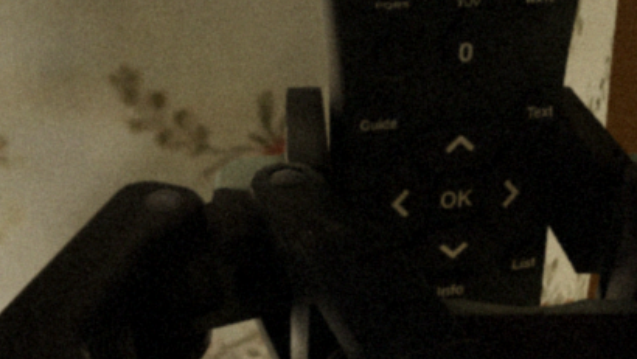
- What's the camera's distance to pixel (x=19, y=353)?
- The camera is 86 millimetres from pixel (x=19, y=353).
- Does pixel (x=229, y=2) appear closer to the camera than pixel (x=524, y=2) in this picture?
- No.
- Say whether pixel (x=271, y=331) sits closer to the lens than pixel (x=295, y=97) does.
- Yes.
- Report the depth value at pixel (x=476, y=45).
- Roughly 135 millimetres from the viewpoint.
